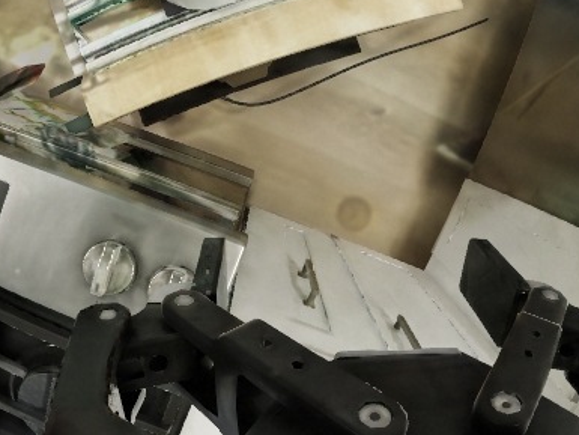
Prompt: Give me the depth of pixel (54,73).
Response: 1.243 m.

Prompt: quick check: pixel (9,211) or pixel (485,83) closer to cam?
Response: Pixel (9,211).

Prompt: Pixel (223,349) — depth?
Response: 0.093 m.

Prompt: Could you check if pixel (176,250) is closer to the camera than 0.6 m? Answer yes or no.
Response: Yes.

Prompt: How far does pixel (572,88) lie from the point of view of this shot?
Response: 0.875 m.

